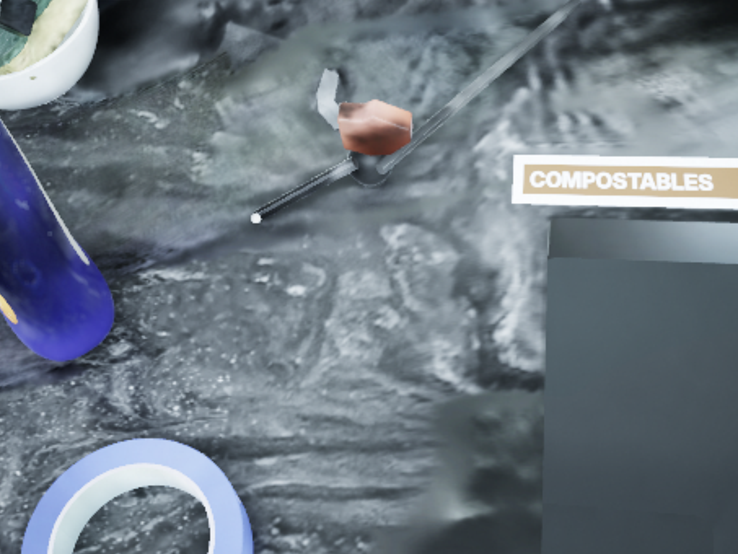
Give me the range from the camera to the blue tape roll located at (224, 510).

46.0 centimeters

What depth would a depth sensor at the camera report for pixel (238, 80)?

64.1 centimeters

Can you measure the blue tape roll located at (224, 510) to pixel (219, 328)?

11.7 centimeters

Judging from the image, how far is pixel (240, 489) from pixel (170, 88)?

28.4 centimeters

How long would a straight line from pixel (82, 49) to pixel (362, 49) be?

17.9 centimeters

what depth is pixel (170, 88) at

64.4 centimeters

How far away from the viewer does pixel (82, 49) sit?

61.5 centimeters

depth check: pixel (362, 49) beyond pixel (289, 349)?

Yes

